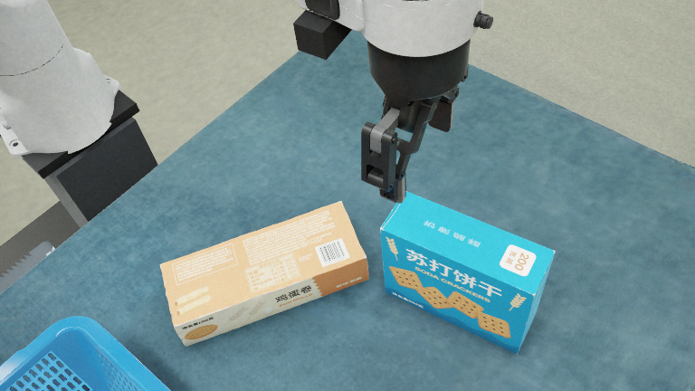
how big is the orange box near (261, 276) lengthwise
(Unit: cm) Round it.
22 centimetres
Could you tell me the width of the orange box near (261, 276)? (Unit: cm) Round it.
10 centimetres
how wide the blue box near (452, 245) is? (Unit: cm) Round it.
17 centimetres
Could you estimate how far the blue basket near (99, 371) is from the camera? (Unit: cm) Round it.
71 centimetres
